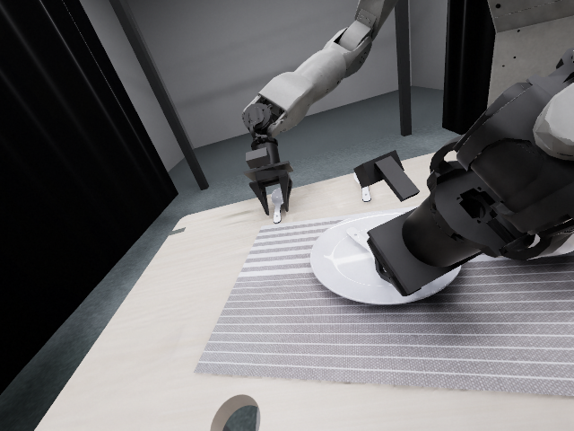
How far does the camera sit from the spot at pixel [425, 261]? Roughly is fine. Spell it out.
twenty-three centimetres

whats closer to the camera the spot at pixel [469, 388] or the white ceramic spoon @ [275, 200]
the spot at pixel [469, 388]

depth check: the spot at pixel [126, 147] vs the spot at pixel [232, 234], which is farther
the spot at pixel [126, 147]

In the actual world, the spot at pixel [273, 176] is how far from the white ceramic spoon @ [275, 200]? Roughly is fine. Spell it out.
nine centimetres

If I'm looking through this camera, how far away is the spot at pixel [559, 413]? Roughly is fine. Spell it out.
nineteen centimetres

